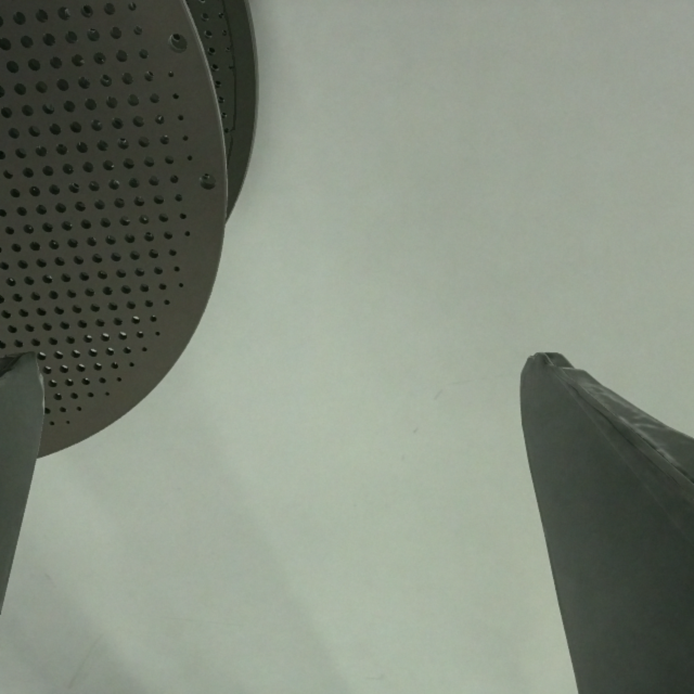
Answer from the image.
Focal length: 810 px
From the tips of the fingers, how far forward along the approach axis is the spot at pixel 415,126 in m?

0.108 m.

Give me the side offset to the spot at pixel 415,126, measured from the fingertips. (in m)

Right: 0.035 m.

what's the forward distance to the spot at pixel 18,238 from the fingertips along the gripper's axis
(in m)

0.051 m.

